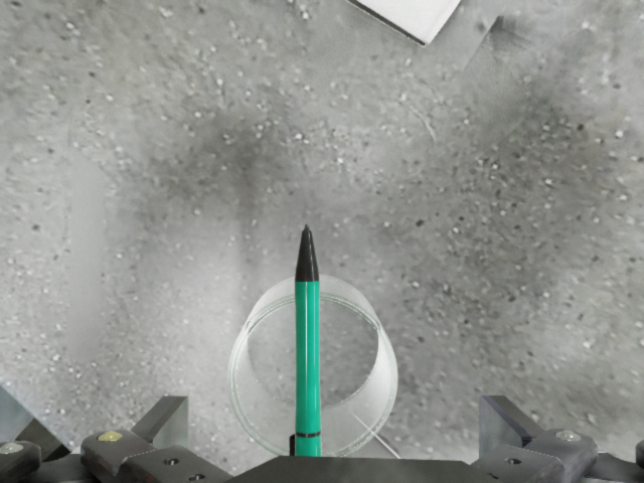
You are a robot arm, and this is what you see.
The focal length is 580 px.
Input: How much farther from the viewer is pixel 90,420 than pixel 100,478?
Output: about 9.1 inches
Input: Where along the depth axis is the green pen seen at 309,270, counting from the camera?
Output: about 9.6 inches
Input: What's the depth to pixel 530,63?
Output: about 13.6 inches
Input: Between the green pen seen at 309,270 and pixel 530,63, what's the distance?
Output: about 8.0 inches
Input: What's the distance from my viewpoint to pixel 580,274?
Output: about 13.7 inches
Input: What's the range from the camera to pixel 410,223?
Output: about 13.6 inches
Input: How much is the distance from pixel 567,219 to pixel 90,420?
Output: about 12.1 inches
